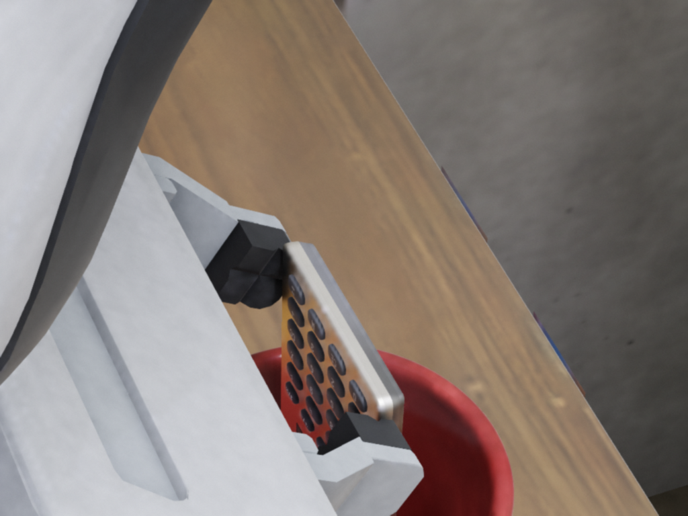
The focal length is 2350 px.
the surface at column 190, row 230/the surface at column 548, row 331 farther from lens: surface at column 548, row 331
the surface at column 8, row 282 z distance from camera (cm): 29.6
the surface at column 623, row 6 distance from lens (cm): 141.2
